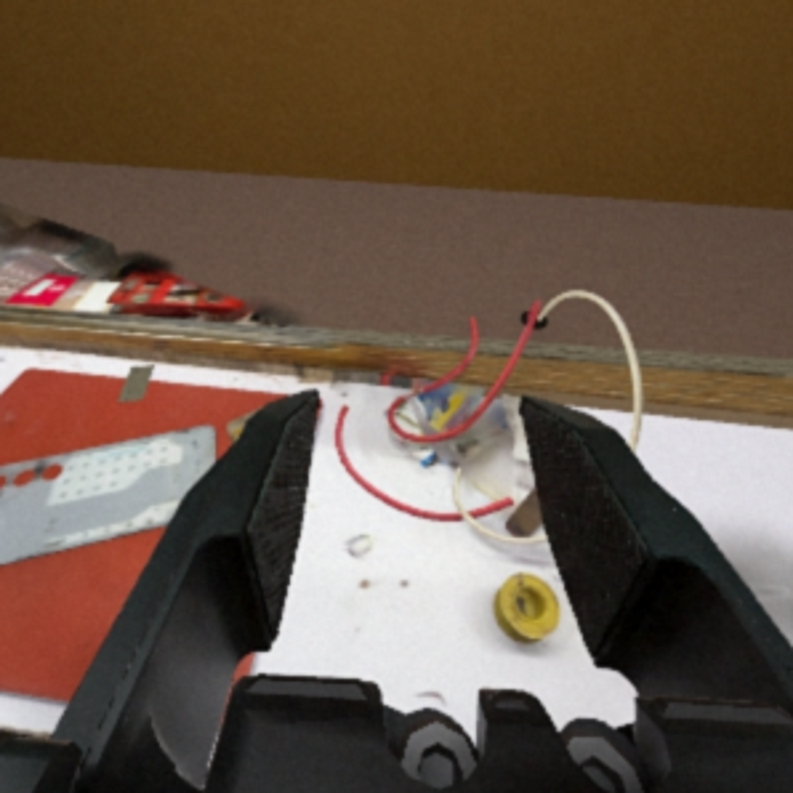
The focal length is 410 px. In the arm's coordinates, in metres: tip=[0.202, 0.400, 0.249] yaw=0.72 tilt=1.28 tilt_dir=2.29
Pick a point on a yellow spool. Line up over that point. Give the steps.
Yellow spool: pixel (530, 602)
Going straight down, the gripper lands at: (390, 596)
Offset right in the picture ≈ 0.079 m
Offset up in the picture ≈ 0.000 m
Picture right, in the arm's axes = (cos(yaw), sin(yaw)) = (cos(0.72), sin(0.72)) = (0.752, 0.659)
Picture up, in the arm's axes = (-sin(yaw), cos(yaw)) = (-0.659, 0.752)
Move = offset right × picture right + offset up × picture up = 0.079 × (0.752, 0.659) + 0.000 × (-0.659, 0.752) = (0.059, 0.052) m
New position = tip + move = (0.202, 0.400) + (0.059, 0.052) = (0.261, 0.452) m
Distance to move = √(0.059² + 0.052²) = 0.079 m
Lined up before moving (within 0.02 m)? 0.079 ≥ 0.02, so no
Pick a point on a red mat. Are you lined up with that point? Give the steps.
Red mat: pixel (43, 610)
Going straight down, the gripper lands at: (390, 596)
Offset right in the picture ≈ -0.193 m
Offset up in the picture ≈ -0.017 m
Picture right, in the arm's axes = (cos(yaw), sin(yaw)) = (cos(0.72), sin(0.72)) = (0.752, 0.659)
Picture up, in the arm's axes = (-sin(yaw), cos(yaw)) = (-0.659, 0.752)
Move = offset right × picture right + offset up × picture up = -0.193 × (0.752, 0.659) + (-0.017) × (-0.659, 0.752) = (-0.134, -0.140) m
New position = tip + move = (0.202, 0.400) + (-0.134, -0.140) = (0.068, 0.260) m
Distance to move = √((-0.134)² + (-0.140)²) = 0.194 m
Lined up (within 0.02 m)? 0.194 ≥ 0.02, so no
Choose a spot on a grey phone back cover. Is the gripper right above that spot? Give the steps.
Grey phone back cover: pixel (33, 520)
Going straight down, the gripper lands at: (390, 596)
Offset right in the picture ≈ -0.230 m
Offset up in the picture ≈ 0.032 m
Picture right, in the arm's axes = (cos(yaw), sin(yaw)) = (cos(0.72), sin(0.72)) = (0.752, 0.659)
Picture up, in the arm's axes = (-sin(yaw), cos(yaw)) = (-0.659, 0.752)
Move = offset right × picture right + offset up × picture up = -0.230 × (0.752, 0.659) + 0.032 × (-0.659, 0.752) = (-0.194, -0.128) m
New position = tip + move = (0.202, 0.400) + (-0.194, -0.128) = (0.008, 0.272) m
Distance to move = √((-0.194)² + (-0.128)²) = 0.232 m
Lined up (within 0.02 m)? 0.232 ≥ 0.02, so no
